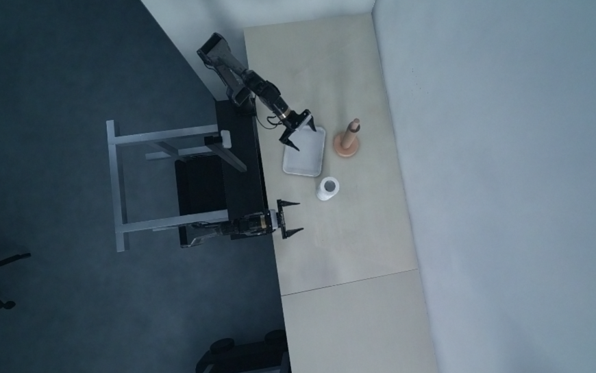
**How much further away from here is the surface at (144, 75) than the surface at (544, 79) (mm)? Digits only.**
1766

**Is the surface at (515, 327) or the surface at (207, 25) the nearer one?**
surface at (515, 327)

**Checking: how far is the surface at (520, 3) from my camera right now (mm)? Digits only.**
528

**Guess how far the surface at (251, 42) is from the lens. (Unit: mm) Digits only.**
1431

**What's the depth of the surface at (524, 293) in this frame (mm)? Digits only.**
594

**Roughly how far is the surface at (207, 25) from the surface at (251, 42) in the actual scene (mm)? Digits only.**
230

